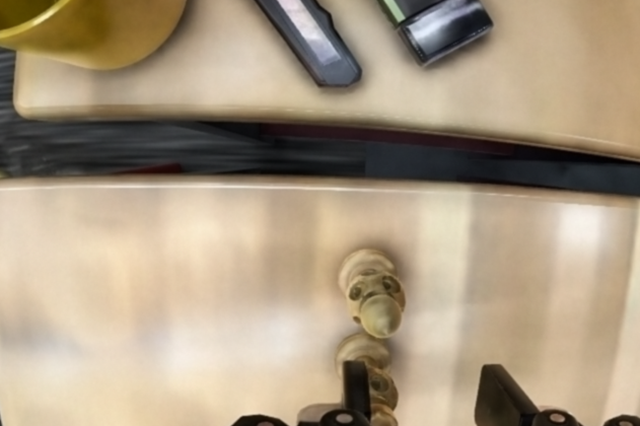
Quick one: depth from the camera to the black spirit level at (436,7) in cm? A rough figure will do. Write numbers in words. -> Twenty-two centimetres.
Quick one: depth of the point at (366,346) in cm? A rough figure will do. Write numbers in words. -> Twenty-six centimetres.
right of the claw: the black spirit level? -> Yes.
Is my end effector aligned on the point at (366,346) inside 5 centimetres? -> Yes.
